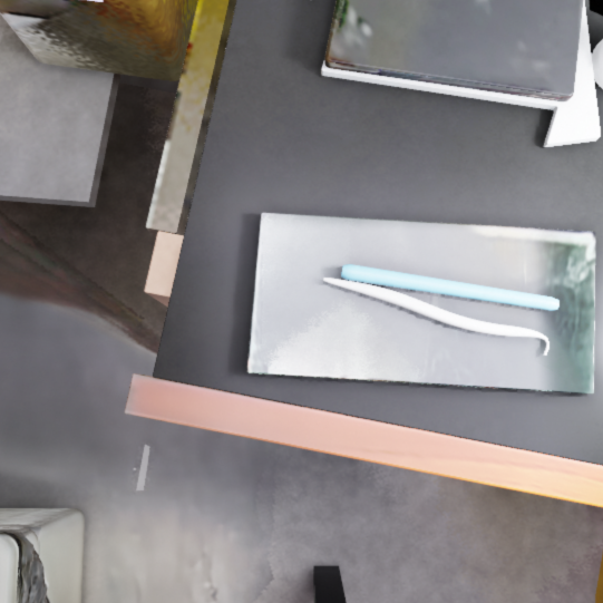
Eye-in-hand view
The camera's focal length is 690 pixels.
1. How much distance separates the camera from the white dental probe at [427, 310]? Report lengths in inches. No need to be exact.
The depth is 15 in.
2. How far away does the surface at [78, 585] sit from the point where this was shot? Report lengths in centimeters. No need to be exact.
Close to 112 cm.
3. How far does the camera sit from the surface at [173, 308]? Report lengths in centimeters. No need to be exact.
It's roughly 40 cm from the lens.
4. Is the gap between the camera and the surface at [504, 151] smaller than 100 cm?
yes
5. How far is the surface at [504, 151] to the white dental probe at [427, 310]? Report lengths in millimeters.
About 112 mm apart.
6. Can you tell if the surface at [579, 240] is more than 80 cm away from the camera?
no
